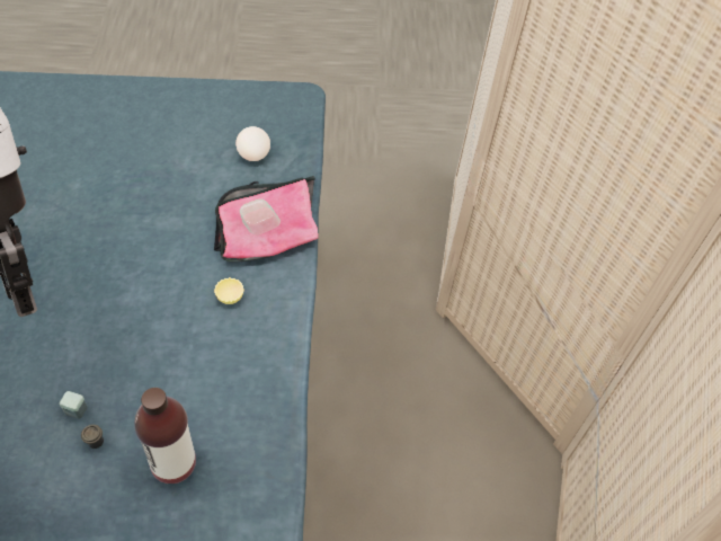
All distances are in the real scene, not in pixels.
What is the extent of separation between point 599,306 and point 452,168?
1049mm

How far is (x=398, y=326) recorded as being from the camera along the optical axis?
2.17 meters

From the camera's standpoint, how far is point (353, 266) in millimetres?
2276

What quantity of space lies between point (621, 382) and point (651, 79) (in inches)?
25.23

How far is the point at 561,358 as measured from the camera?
1.78 m

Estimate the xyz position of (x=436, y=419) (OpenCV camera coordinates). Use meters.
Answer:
(0.193, 0.378, 2.006)

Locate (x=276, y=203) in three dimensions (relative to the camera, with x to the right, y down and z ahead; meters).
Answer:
(-0.148, -0.118, 1.393)

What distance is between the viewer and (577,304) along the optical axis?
163.4 centimetres

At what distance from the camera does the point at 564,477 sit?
187.7 centimetres

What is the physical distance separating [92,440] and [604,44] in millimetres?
974

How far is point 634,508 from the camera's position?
1.28m

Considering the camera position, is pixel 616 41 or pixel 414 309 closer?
pixel 616 41

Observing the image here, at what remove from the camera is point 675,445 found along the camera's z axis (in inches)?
45.55

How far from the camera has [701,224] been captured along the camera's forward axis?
125.3 cm

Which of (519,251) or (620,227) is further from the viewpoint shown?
(519,251)

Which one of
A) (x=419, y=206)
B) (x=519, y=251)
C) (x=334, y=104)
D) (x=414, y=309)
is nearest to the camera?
(x=519, y=251)

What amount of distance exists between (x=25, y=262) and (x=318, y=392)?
1.23m
